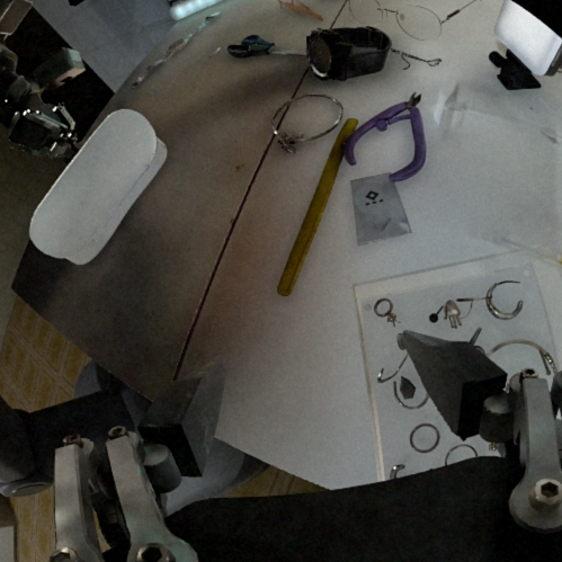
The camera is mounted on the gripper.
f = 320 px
The small plastic bag located at column 382, row 202 and the white glasses case located at column 128, row 149: which one is nearer to the camera?
That's the small plastic bag.
Q: distance between the white glasses case located at column 128, row 149 and the small plastic bag located at column 382, row 202, in inches?
Around 8.9 inches.
depth of the wire eyeglasses located at column 429, row 25
(in inches)
Looks like 9.3 inches.
Let me know whether the spot at pixel column 202, row 374 is farther from the camera than 6 inches. (yes/no)
No
The wire eyeglasses located at column 429, row 25 and the purple handled pliers located at column 407, row 171: distance, in inches?
Best guess: 7.9 inches.
How distant is the spot at pixel column 469, row 346 from the spot at pixel column 202, row 374, in inches?
Estimated: 3.6 inches.
the depth at the purple handled pliers located at column 407, row 171, in inches?
Maybe 8.2 inches.
Guess how far the spot at pixel column 473, row 390 is from the lens. (in inches)
Close to 2.9 inches.
